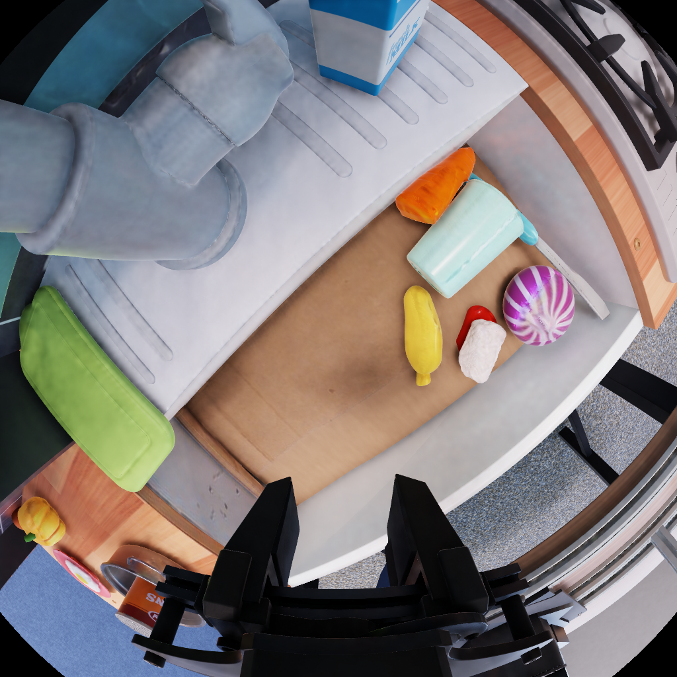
Quick check: the yellow toy banana wider than 2 in? Return a boolean.
False
